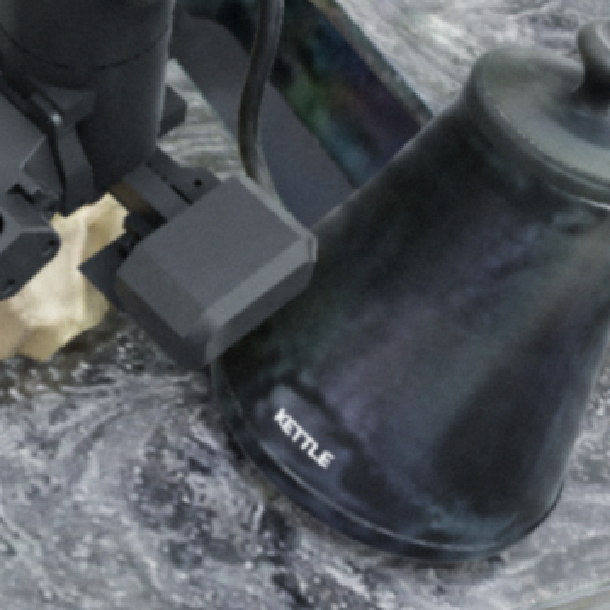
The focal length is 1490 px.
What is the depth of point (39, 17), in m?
0.441
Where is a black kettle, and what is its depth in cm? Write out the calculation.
Position in the image: (418, 281)
Endpoints: (317, 522), (562, 192)
Apparent span = √((562 − 317)² + (522 − 192)²) = 411 px
Actual span ≈ 15.1 cm
Depth = focal length × actual span / apparent span = 1490 × 15.1 / 411 = 54.7 cm
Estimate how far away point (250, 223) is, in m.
0.495
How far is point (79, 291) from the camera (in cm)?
56.5
